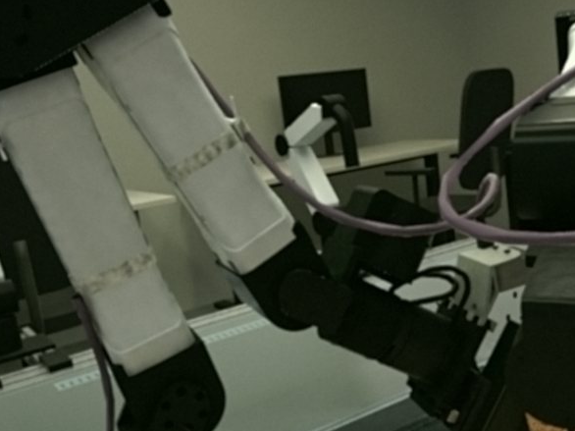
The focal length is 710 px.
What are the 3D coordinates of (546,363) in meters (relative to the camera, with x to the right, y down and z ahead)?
(0.123, 0.071, 0.326)

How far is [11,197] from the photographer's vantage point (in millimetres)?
2244

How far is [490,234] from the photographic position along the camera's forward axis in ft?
0.97

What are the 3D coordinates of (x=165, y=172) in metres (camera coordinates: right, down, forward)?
(-0.081, -0.028, 0.488)

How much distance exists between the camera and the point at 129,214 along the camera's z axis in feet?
1.55

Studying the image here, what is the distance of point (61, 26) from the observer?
0.42 meters

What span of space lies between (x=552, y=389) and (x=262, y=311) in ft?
0.74

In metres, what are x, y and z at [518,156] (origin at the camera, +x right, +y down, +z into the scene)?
(0.123, -0.031, 0.370)

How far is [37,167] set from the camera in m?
0.45

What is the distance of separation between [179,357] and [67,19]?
0.22 meters

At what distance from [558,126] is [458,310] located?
23.2cm

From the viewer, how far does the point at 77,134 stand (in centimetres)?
45.2

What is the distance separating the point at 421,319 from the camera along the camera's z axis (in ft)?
1.83

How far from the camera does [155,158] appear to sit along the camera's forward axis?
0.49 meters

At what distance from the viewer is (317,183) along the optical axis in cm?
139.0
